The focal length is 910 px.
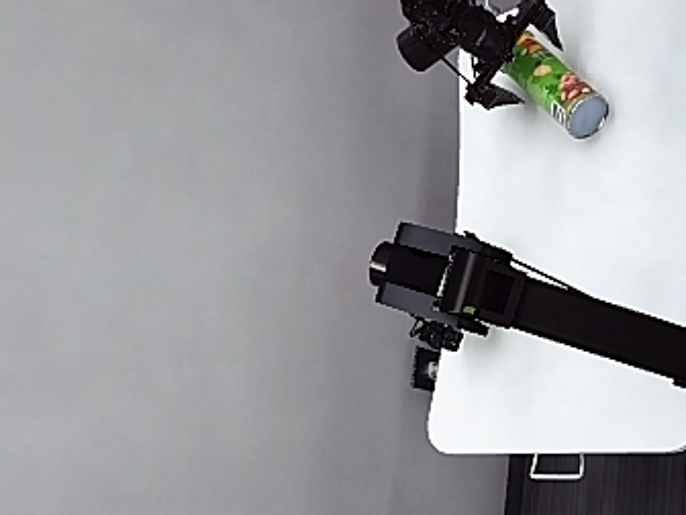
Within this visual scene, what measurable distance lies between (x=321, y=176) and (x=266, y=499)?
60.4 cm

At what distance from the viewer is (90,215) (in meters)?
1.438

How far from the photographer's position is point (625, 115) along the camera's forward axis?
4.204 feet

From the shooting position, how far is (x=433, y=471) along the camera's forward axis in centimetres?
184.4

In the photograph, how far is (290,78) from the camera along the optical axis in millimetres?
1733

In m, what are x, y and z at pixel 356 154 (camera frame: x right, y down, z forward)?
(0.030, -0.195, 1.816)

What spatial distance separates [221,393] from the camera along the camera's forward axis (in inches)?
60.61

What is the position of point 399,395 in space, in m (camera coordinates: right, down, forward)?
(0.114, 0.277, 1.807)

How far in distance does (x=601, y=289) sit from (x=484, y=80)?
348mm

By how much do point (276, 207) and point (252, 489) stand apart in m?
0.499

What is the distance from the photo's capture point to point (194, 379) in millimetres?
1511

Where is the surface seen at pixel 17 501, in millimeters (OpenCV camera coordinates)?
(-454, 345, 1298)

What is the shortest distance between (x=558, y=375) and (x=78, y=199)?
0.756m

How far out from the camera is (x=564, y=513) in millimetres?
1919

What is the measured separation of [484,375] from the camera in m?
1.341

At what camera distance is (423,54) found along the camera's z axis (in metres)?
1.293
